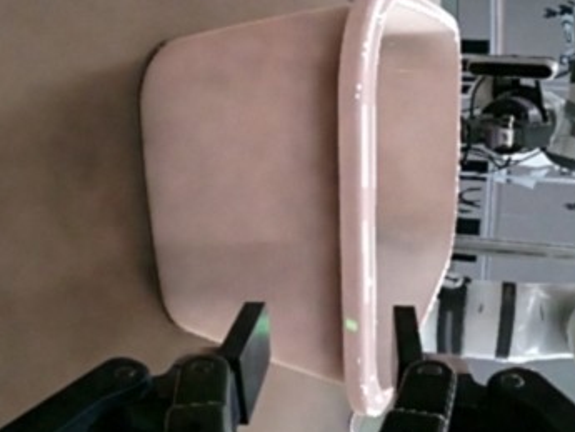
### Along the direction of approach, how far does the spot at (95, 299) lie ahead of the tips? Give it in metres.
Approx. 0.076 metres.

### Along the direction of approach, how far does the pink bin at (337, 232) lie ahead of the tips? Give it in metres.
Approx. 0.076 metres.

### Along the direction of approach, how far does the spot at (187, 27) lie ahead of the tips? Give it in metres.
Approx. 0.172 metres.

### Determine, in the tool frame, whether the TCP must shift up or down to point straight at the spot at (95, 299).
The gripper should go down.

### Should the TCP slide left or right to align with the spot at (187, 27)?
Going by the photo, left.

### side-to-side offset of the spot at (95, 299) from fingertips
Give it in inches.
It comes to 5.2 inches left.

